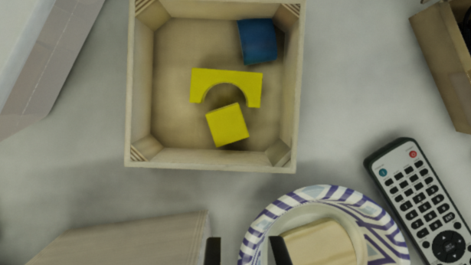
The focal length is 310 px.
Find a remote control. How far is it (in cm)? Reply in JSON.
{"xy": [423, 190], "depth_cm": 27.9}
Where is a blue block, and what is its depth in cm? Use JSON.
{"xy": [253, 31], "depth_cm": 27.2}
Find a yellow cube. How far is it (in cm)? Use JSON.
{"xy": [221, 130], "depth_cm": 26.3}
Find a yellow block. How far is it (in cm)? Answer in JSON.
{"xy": [212, 78], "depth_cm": 26.0}
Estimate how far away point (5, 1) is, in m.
0.171
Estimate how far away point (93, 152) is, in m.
0.298
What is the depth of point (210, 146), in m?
0.294
